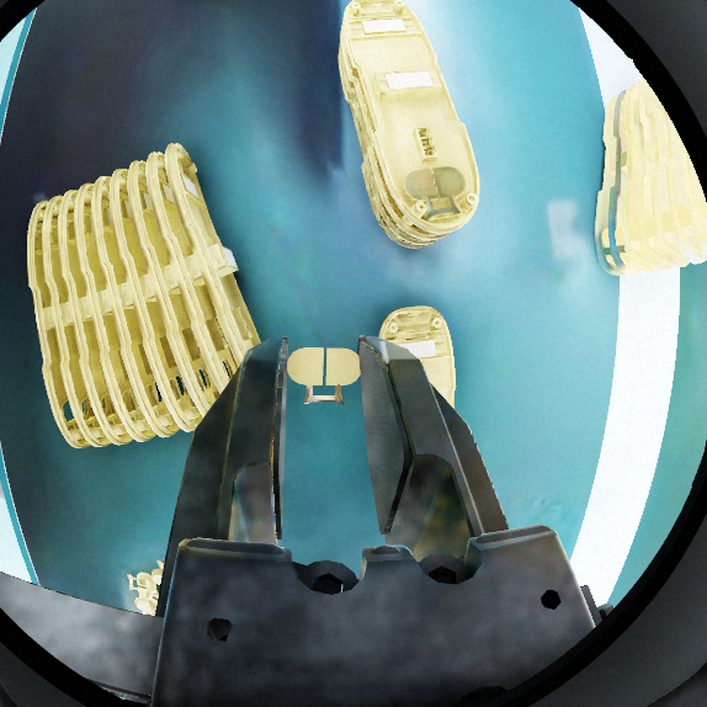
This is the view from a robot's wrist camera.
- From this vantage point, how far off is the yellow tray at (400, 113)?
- 0.115 m.
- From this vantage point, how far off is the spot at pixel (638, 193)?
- 0.126 m.
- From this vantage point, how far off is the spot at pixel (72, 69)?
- 0.119 m.
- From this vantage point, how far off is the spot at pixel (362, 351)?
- 0.102 m.
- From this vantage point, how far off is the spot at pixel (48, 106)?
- 0.121 m.
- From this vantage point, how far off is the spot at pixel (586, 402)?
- 0.171 m.
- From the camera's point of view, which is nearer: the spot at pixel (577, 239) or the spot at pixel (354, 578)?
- The spot at pixel (354, 578).
